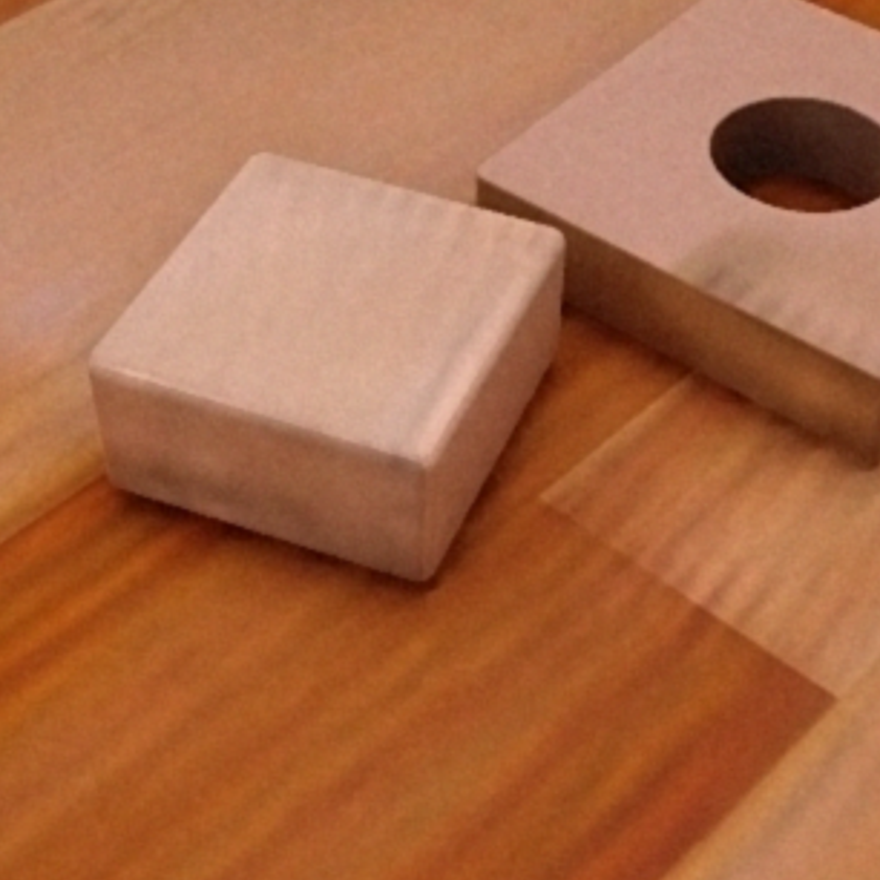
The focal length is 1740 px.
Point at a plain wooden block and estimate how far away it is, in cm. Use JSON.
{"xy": [329, 326], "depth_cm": 13.7}
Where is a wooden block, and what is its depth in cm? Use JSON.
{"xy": [645, 260], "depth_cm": 15.1}
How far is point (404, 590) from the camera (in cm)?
13.8
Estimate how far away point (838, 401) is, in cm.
14.5
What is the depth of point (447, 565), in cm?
14.0
